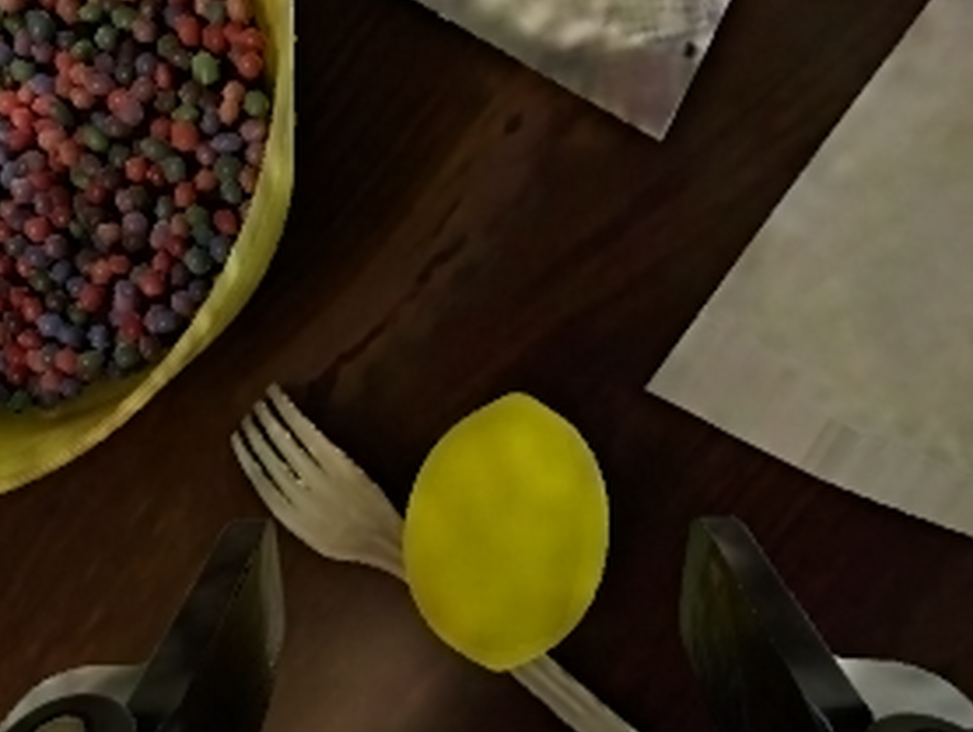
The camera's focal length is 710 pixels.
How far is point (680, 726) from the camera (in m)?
0.18
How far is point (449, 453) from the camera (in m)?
0.15
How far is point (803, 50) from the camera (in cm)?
17.3
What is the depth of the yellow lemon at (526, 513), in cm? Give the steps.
True span ≈ 5.1 cm
Edge pixels: (423, 617), (590, 450)
Span in pixels = √((590 − 423)² + (617 − 450)²) = 236 px
Distance from the camera = focal length × true span / span in pixels = 710 × 5.1 / 236 = 15.3 cm
